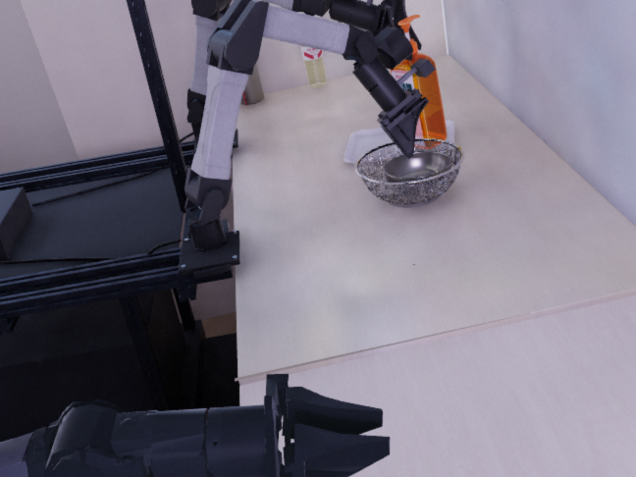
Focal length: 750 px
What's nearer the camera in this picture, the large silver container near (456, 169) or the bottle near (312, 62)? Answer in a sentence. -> When the large silver container near (456, 169) and the bottle near (312, 62) are compared by distance to the camera, the closer is the large silver container.
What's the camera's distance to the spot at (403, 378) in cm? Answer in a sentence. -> The depth of the spot at (403, 378) is 106 cm.
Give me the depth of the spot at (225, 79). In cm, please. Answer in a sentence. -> Measured from the camera, the spot at (225, 79) is 132 cm away.
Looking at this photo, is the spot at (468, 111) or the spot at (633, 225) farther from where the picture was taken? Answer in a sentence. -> Seen from the camera, of the spot at (468, 111) and the spot at (633, 225) the further one is the spot at (468, 111).
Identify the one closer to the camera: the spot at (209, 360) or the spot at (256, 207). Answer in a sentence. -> Of the spot at (209, 360) and the spot at (256, 207), the lower depth value goes to the spot at (256, 207).
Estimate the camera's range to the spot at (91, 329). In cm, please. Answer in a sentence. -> The estimated depth of the spot at (91, 329) from the camera is 170 cm.
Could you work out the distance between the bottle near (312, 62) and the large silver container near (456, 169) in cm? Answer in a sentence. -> The estimated distance from the large silver container near (456, 169) to the bottle near (312, 62) is 94 cm.
